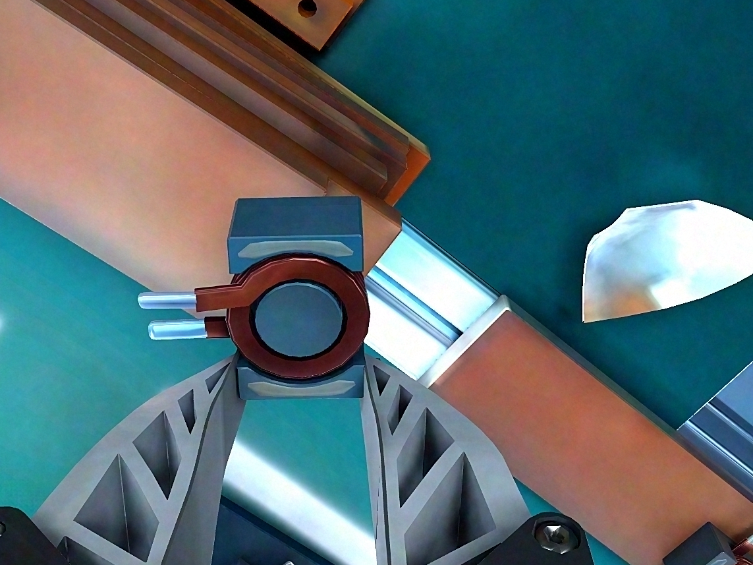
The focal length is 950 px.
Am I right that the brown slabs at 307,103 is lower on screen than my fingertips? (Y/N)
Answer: N.
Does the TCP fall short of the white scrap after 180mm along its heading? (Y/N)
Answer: N
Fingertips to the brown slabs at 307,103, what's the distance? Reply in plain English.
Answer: Close to 86mm.
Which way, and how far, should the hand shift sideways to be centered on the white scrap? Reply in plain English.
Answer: 109mm to the right, more or less.
